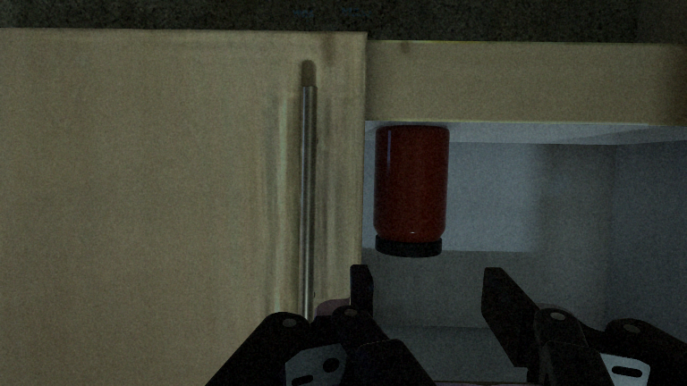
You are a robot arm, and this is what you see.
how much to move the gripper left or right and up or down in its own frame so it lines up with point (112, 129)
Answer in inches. 9.0 in left; 2.1 in up
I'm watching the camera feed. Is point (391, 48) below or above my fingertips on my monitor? above
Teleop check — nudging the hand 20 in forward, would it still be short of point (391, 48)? no
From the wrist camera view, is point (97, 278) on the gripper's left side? yes
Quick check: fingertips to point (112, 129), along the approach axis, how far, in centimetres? 17.0 cm
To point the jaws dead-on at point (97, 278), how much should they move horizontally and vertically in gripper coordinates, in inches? 9.8 in left; 2.8 in down
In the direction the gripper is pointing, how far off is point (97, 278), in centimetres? 15.1 cm
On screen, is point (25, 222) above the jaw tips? yes
